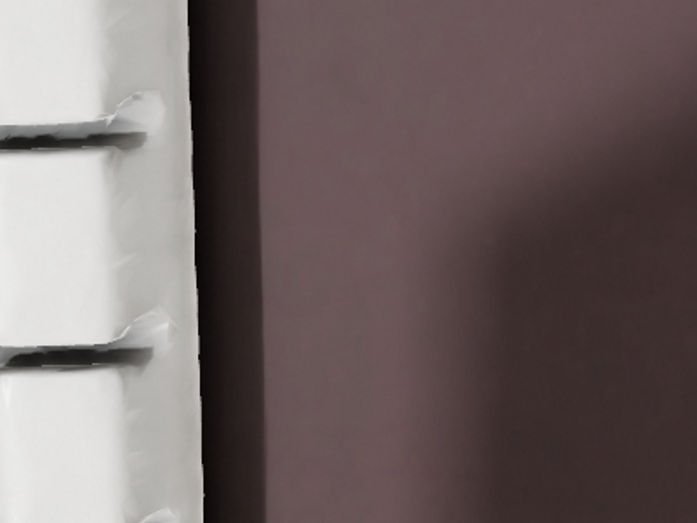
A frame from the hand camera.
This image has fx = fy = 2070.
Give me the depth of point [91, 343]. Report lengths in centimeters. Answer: 13.5 centimeters
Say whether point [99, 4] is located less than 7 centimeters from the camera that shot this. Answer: No
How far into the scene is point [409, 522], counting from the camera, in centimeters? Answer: 15.8 centimeters
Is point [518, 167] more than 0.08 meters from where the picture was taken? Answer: Yes
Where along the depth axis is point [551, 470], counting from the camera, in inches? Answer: 6.2 inches
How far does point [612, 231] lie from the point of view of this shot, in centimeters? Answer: 15.1 centimeters
